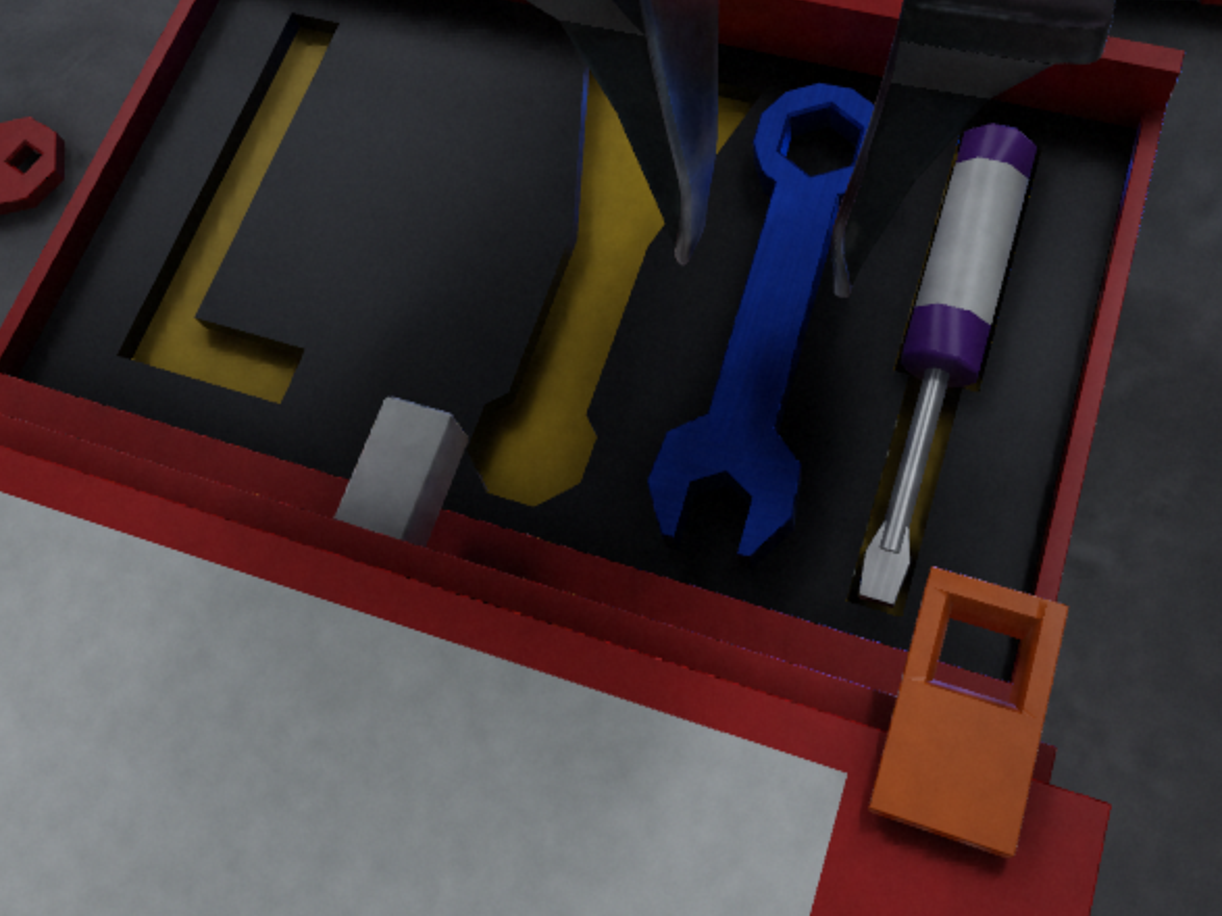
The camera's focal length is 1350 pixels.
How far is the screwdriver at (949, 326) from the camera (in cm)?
29.2
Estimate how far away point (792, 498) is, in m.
0.266
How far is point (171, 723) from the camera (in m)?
0.208
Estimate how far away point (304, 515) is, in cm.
22.8
